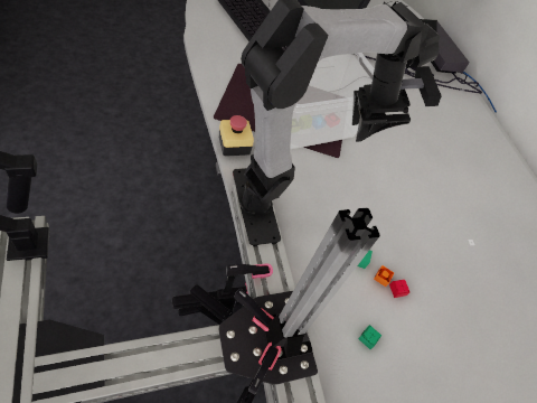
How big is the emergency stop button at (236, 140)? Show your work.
Actual size ≈ 9.8 cm
Endpoints: (236, 115), (236, 155)
Apparent size = 155 - 115 = 40 px
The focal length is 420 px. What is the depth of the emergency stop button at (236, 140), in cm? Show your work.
Depth = focal length * actual size / apparent size = 420 * 9.8 / 40 = 102.9 cm
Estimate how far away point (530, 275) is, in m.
1.06
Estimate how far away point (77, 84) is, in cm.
201.9
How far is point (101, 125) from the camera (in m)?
1.91
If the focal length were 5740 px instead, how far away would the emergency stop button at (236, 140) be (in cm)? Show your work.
Depth = focal length * actual size / apparent size = 5740 * 9.8 / 40 = 1406.3 cm
